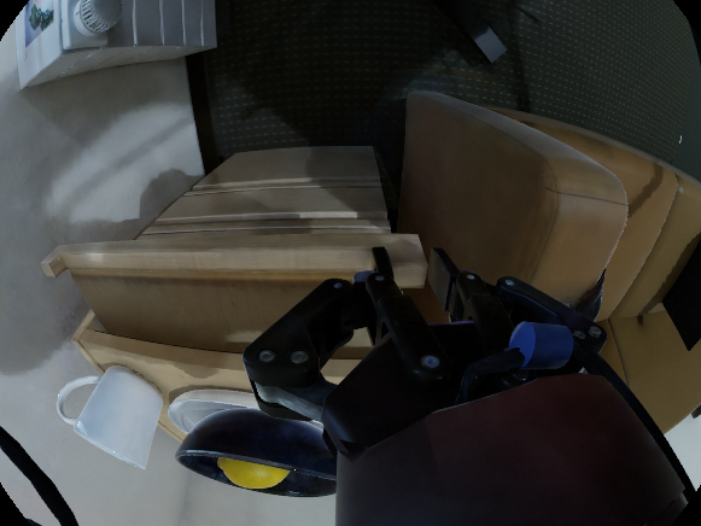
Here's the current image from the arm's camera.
When the white cup at <101, 420> and the black laptop at <669, 302> are compared by camera distance, the farther is the black laptop.
The camera sees the point at <632, 253> at a depth of 0.445 meters.
Between the white cup at <101, 420> and the black laptop at <669, 302>, the distance is 1.351 meters.
The depth of the point at <584, 215> is 0.154 meters.
Depth comparison of the point at <196, 445> and the point at <659, 176>: the farther is the point at <659, 176>.
